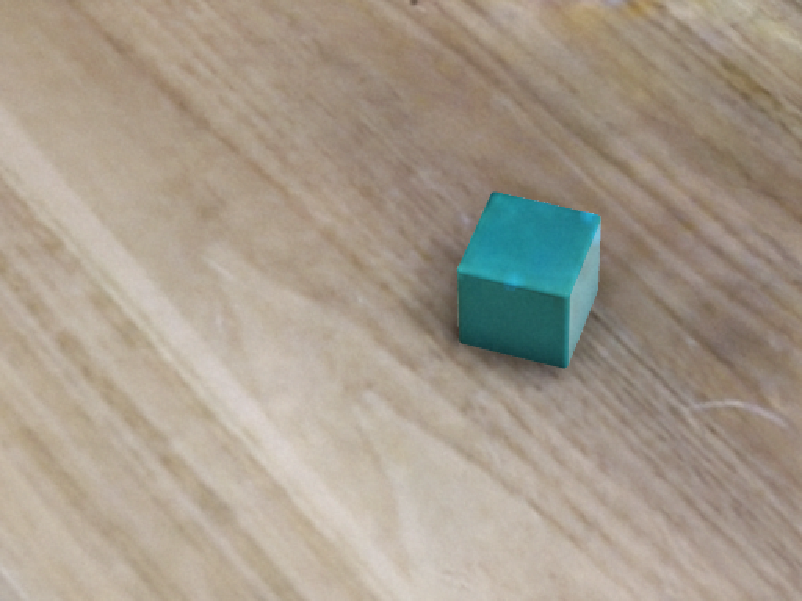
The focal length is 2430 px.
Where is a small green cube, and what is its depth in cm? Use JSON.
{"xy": [539, 288], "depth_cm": 53.2}
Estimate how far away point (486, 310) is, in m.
0.543
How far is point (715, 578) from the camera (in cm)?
51.1
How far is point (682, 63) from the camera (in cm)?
61.6
